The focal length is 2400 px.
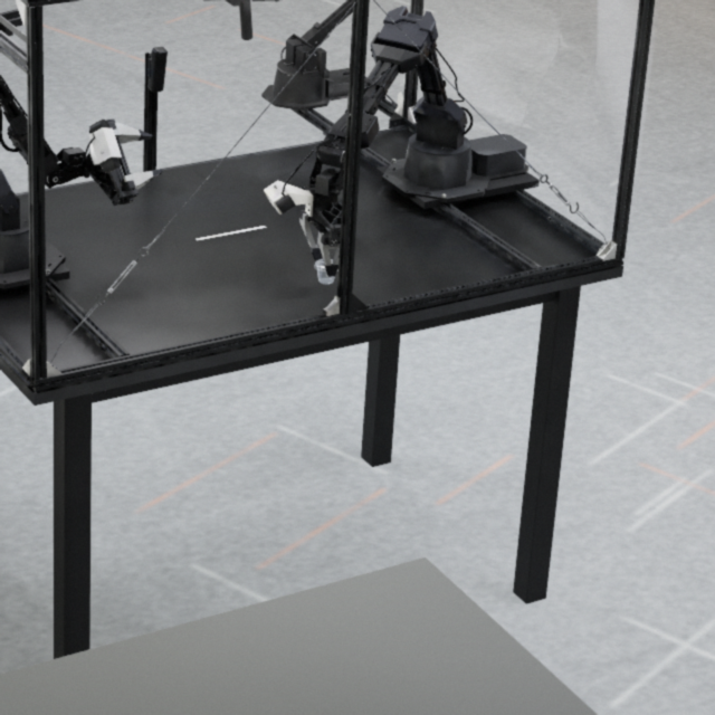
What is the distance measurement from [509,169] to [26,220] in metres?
1.037

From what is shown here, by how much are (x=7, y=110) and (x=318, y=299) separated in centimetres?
64.4

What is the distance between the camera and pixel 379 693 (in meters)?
2.467

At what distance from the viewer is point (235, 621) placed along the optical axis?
2.567 meters

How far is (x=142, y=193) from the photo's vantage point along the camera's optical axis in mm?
4669

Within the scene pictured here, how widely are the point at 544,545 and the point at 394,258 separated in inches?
27.57

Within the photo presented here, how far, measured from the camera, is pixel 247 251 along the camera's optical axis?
4.461 meters

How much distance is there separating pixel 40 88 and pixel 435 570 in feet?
4.399

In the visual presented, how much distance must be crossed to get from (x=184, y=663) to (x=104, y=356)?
161.6 cm

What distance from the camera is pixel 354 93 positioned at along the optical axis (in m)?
4.007

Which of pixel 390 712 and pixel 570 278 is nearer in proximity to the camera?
pixel 390 712

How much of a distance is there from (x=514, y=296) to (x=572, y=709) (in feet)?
6.521

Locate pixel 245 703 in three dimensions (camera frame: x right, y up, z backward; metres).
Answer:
(-0.114, -0.351, -2.438)

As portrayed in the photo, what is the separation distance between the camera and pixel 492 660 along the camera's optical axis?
253.0 centimetres

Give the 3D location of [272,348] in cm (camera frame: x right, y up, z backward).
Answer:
(-14.8, 1.6, -414.7)

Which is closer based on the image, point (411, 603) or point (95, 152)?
point (411, 603)

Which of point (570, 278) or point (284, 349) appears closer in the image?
point (284, 349)

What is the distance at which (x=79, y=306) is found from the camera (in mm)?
4170

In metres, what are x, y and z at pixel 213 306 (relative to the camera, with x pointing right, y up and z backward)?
(-0.254, 0.090, -4.252)

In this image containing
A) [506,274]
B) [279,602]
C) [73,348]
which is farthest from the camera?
[506,274]

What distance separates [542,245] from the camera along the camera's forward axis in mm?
4563

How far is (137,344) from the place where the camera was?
13.472 feet

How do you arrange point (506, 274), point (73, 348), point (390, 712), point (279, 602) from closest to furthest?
point (390, 712), point (279, 602), point (73, 348), point (506, 274)
